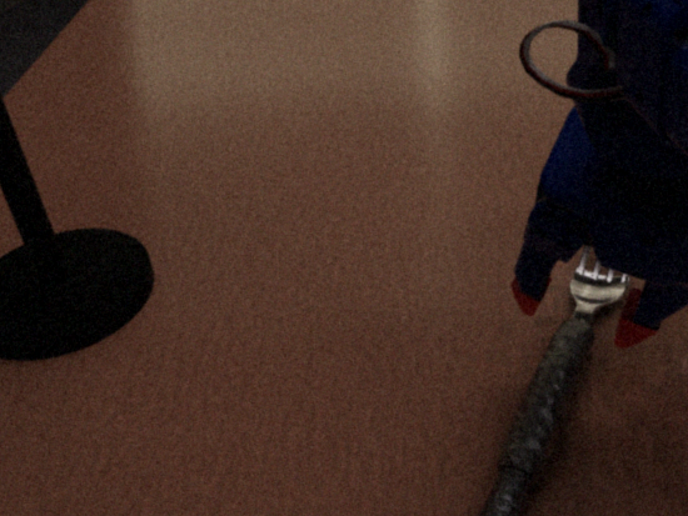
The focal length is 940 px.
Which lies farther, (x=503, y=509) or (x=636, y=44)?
(x=503, y=509)

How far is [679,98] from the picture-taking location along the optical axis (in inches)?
7.91

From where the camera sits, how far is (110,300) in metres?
0.48

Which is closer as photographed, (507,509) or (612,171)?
(612,171)

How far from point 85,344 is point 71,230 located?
0.10 meters

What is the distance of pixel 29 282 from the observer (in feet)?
1.65

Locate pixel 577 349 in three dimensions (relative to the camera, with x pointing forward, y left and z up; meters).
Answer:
(0.406, -0.102, -0.040)

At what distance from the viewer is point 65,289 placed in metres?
0.49

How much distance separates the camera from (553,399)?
38.3cm

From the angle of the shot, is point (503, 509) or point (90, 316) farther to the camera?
point (90, 316)

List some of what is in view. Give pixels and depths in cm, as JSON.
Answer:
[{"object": "fork", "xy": [543, 417], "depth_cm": 37.7}]

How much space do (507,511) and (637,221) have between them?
125 mm

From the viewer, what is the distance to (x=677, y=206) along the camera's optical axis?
28.8 centimetres

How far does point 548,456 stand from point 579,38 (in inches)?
7.08

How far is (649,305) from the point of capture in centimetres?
34.2

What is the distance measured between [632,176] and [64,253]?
339 mm

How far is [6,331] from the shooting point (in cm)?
47.5

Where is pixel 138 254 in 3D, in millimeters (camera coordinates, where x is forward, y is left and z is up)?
(516, 113, 2)
